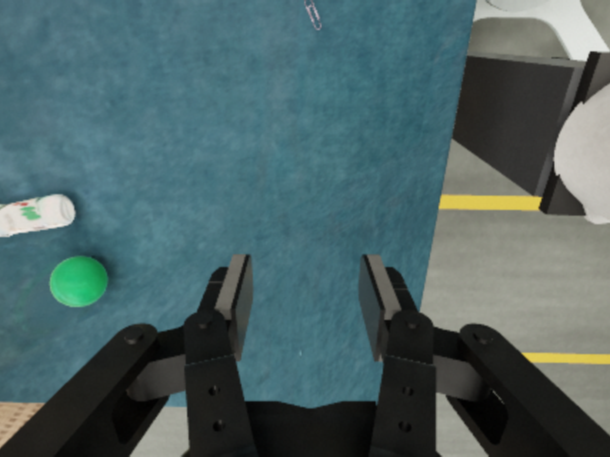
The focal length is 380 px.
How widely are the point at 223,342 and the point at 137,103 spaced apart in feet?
1.249

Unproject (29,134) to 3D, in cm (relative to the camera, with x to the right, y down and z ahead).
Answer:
(-30.9, -10.5, 42.6)

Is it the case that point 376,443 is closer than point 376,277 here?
Yes

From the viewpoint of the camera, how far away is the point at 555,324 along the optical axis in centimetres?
146.7

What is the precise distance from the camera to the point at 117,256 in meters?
0.495

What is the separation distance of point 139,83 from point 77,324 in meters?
0.359

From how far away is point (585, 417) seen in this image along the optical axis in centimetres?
8.5

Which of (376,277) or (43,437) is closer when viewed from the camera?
(43,437)

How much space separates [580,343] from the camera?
4.941 feet

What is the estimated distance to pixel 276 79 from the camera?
1.305 ft

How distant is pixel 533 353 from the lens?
153.1cm

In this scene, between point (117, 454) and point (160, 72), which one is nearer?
point (117, 454)

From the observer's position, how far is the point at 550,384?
9.3cm

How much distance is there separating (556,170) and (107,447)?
479 mm

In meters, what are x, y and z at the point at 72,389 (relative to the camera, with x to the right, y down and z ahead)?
(-0.055, 0.038, 0.091)

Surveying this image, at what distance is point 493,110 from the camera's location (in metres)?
0.558

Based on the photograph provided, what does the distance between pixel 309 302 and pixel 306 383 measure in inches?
6.10

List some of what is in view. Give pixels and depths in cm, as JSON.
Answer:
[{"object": "green ball", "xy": [89, 286], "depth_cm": 45.7}, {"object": "small white bottle", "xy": [46, 217], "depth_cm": 43.0}]
